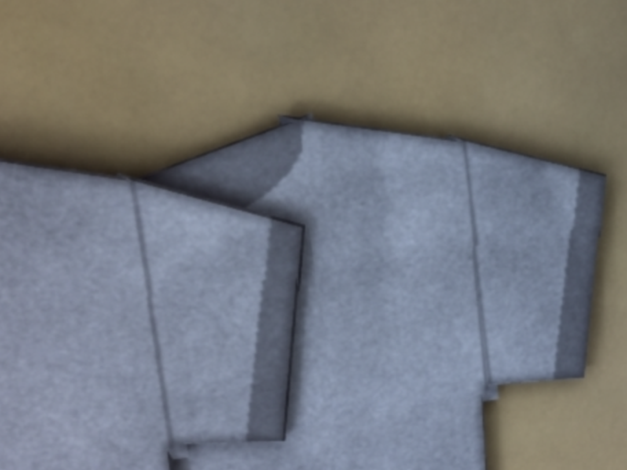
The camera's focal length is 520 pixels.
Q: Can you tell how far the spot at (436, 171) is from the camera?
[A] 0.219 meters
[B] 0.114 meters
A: A
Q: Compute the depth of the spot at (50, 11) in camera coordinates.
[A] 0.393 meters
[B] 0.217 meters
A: B
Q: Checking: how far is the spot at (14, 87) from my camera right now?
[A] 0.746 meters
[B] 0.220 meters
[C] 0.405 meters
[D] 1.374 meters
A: B
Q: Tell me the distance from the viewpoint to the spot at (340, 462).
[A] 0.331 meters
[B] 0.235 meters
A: B
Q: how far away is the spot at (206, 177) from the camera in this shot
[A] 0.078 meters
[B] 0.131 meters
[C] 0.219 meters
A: C
